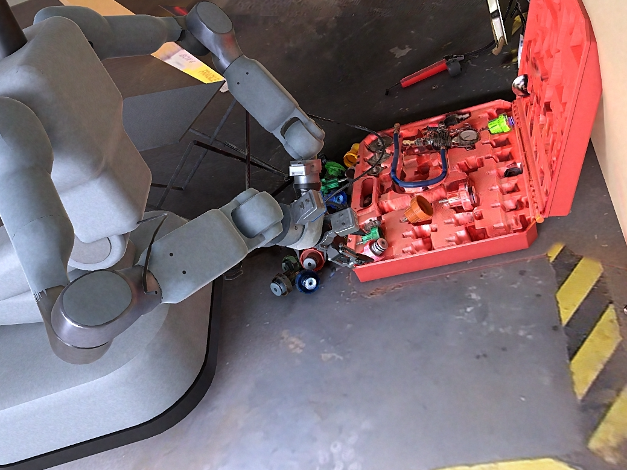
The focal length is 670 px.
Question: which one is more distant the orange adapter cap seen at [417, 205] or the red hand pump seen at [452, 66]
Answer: The red hand pump

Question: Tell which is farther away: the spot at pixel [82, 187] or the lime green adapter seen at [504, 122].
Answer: The lime green adapter seen at [504, 122]

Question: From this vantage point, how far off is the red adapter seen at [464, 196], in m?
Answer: 1.57 metres

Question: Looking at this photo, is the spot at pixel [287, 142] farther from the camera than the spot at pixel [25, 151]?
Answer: Yes

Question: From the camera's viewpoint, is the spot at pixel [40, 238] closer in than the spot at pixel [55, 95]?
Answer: Yes

